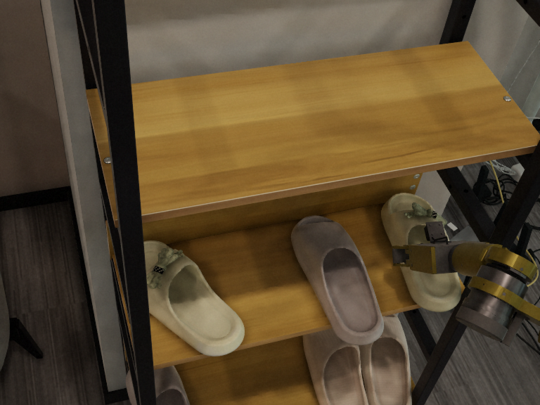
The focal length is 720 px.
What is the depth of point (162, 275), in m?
1.155
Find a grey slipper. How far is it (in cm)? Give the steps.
Pixel: (356, 305)
Endpoints: (315, 292), (365, 266)
Apparent size = √((365 − 315)² + (292 − 266)²) = 56 px
True size ≈ 9.6 cm
Depth = focal length × true size / apparent size = 720 × 9.6 / 56 = 123.4 cm
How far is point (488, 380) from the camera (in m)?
1.939
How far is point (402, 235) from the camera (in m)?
1.282
